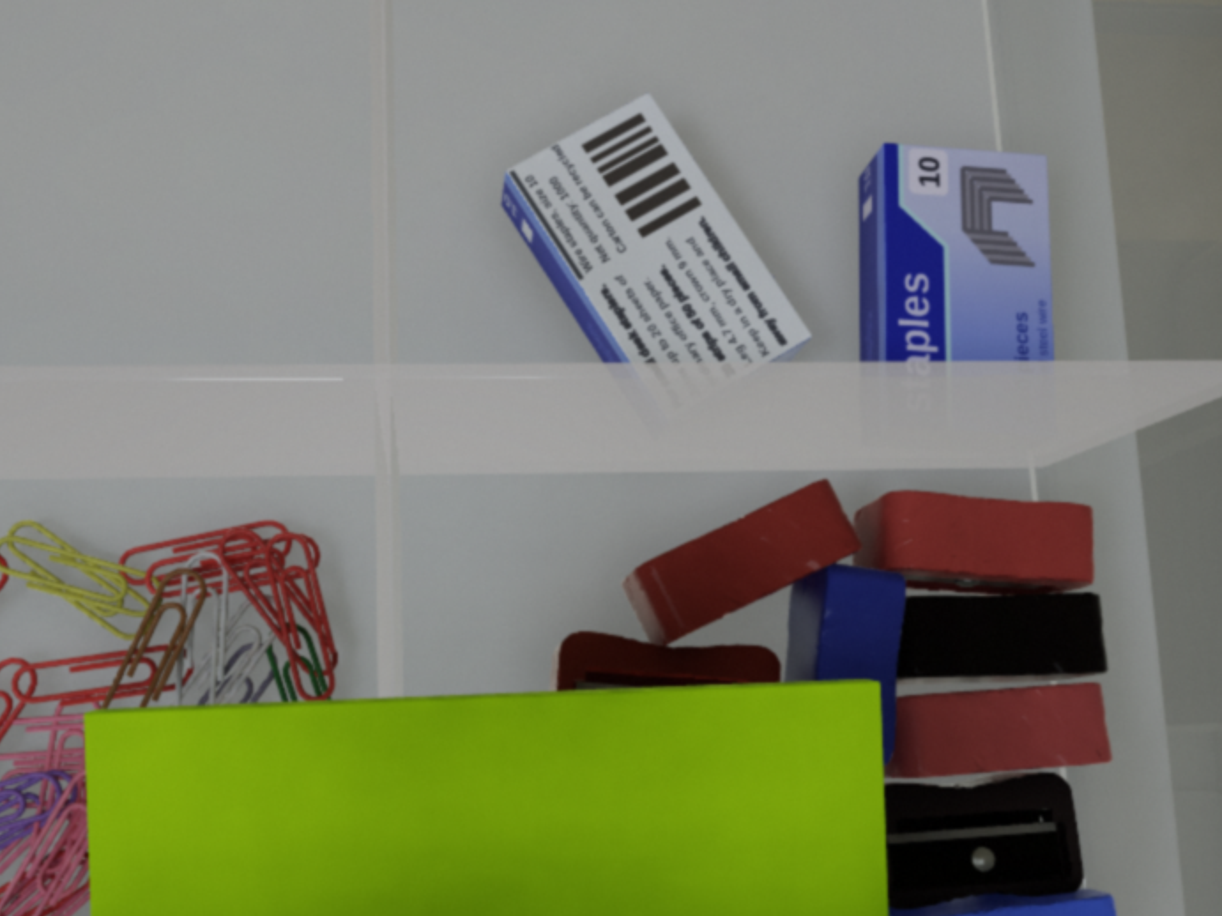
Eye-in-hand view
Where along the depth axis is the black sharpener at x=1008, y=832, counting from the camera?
about 6.9 inches
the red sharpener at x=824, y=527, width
about 0.5 inches
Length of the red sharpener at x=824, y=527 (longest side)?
about 1.4 inches
